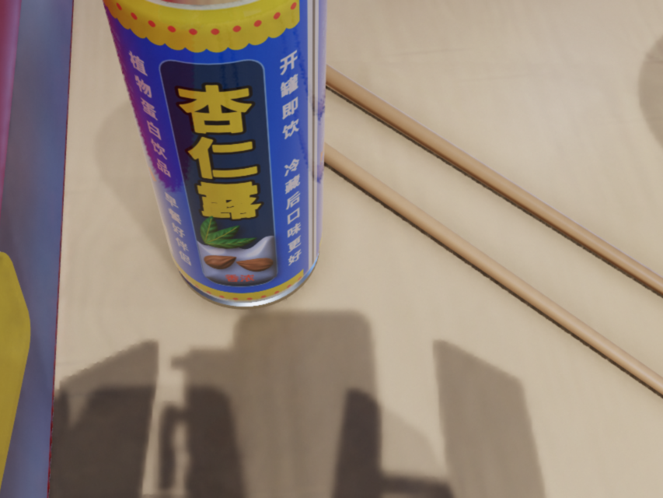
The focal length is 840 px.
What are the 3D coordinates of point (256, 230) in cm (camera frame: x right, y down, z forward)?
(-2.1, -0.5, 23.6)

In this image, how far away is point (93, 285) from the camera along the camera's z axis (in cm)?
28.0

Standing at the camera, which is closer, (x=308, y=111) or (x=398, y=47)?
(x=308, y=111)

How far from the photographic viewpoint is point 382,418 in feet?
0.847

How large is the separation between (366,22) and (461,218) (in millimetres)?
101

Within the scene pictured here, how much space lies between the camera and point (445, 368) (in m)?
0.267

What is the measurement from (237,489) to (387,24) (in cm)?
19.8

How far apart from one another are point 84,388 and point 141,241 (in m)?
0.055

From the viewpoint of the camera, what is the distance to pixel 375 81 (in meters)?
0.331

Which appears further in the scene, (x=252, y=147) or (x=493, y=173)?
(x=493, y=173)

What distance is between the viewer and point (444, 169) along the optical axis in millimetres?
309

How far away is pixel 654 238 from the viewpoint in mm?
295

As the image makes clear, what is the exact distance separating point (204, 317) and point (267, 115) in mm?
97

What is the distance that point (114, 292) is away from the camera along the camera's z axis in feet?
0.916

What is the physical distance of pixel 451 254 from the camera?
290 millimetres

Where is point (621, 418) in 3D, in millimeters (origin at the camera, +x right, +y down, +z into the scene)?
(88, 52, 260)

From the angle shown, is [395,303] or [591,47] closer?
[395,303]
